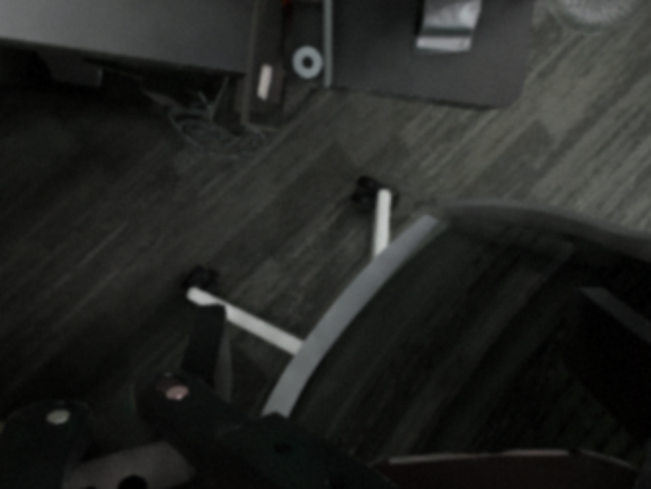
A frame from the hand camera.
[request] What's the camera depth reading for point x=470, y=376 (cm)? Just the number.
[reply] 59.2
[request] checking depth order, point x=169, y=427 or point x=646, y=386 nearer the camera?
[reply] point x=169, y=427
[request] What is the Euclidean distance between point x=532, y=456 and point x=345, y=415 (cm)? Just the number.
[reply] 58.7
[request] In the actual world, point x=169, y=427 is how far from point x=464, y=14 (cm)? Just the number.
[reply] 40.8
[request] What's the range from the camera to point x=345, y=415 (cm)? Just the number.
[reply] 66.5
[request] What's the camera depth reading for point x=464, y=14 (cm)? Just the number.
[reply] 44.1
